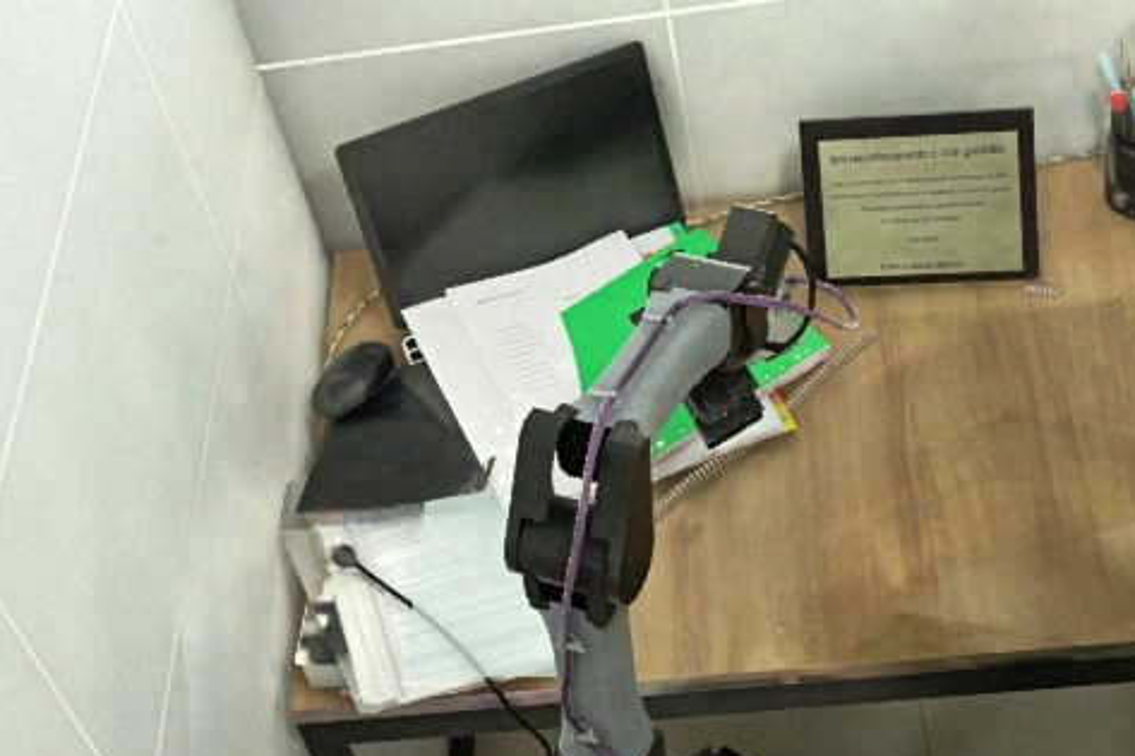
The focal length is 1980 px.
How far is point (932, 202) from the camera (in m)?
2.023
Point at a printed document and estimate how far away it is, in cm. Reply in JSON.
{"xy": [382, 618], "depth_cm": 181.6}
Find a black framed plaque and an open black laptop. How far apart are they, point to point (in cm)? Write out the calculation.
Black framed plaque: pixel (857, 229), depth ≈ 204.6 cm
Open black laptop: pixel (483, 195), depth ≈ 207.4 cm
Gap across the image ≈ 39.0 cm
Depth gap = 207.4 − 204.6 = 2.8 cm
Total distance = √(gap across the image² + depth gap²) = √(39.0² + 2.8²) = 39.1 cm
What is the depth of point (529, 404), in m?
1.952
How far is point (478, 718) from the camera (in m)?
1.833
